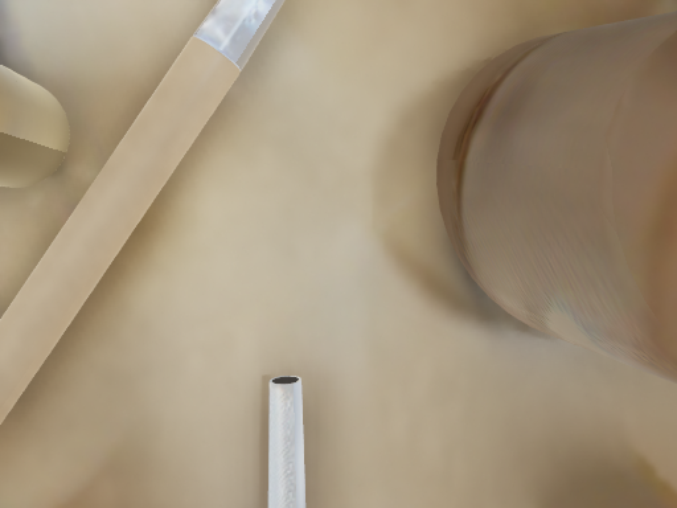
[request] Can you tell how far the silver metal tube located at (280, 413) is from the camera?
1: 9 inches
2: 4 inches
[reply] 2
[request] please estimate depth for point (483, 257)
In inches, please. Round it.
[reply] 4 inches
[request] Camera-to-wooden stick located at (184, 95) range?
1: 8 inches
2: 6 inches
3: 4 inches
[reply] 3
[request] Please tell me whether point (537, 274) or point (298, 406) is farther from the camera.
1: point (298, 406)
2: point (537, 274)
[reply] 1
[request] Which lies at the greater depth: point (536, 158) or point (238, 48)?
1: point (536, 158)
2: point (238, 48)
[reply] 2
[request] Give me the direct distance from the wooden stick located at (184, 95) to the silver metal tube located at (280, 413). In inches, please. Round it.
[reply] 2 inches
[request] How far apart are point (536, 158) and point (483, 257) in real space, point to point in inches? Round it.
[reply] 1 inch
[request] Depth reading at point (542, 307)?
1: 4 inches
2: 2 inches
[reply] 1
